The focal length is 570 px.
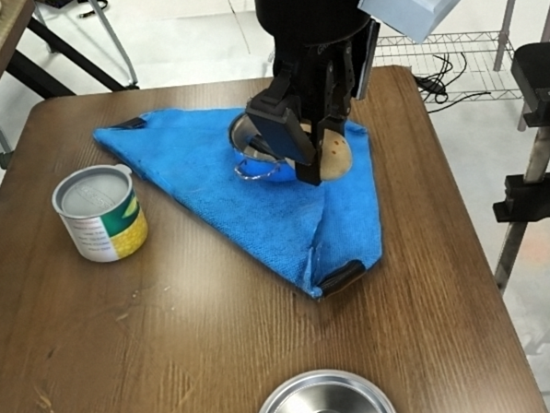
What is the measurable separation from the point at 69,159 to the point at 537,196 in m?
0.466

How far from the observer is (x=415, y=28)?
0.276m

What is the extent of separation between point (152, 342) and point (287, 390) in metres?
0.115

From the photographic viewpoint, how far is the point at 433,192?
20.83 inches

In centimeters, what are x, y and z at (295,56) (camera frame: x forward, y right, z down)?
(35.7, 1.3, -9.1)

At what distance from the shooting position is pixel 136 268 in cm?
49.6

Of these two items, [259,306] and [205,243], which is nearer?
[259,306]

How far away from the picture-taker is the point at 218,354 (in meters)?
0.425

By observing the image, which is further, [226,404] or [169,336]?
[169,336]

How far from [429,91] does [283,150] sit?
1336mm

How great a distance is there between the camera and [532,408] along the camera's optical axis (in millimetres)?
368

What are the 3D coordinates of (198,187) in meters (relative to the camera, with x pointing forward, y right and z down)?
(0.553, -0.072, -0.017)

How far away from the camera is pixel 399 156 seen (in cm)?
57.1

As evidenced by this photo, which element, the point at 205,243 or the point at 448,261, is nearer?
the point at 448,261

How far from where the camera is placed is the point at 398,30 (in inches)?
11.10

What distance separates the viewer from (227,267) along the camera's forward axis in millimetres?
487

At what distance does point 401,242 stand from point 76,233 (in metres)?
0.274
